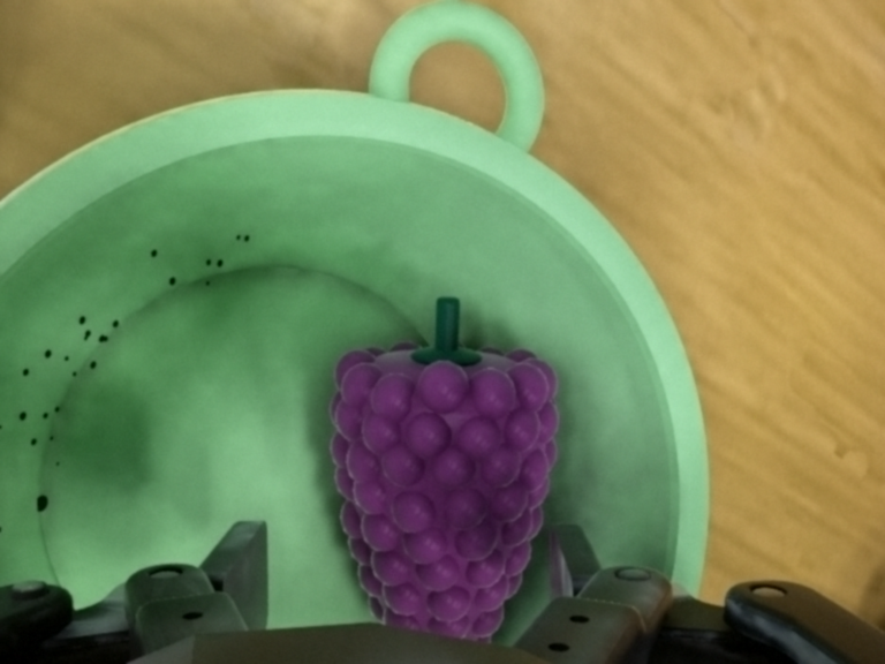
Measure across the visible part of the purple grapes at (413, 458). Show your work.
Actual size ≈ 4.7 cm
Endpoints: (330, 444), (549, 483)
Apparent size = √((549 − 330)² + (483 − 444)²) = 222 px
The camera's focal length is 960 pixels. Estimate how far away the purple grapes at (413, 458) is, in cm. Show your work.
Depth = focal length × actual size / apparent size = 960 × 4.7 / 222 = 20.3 cm
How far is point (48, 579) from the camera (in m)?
0.196
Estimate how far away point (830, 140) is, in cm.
27.5
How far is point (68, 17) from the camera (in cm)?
19.5
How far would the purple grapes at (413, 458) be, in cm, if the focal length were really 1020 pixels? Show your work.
Depth = focal length × actual size / apparent size = 1020 × 4.7 / 222 = 21.6 cm
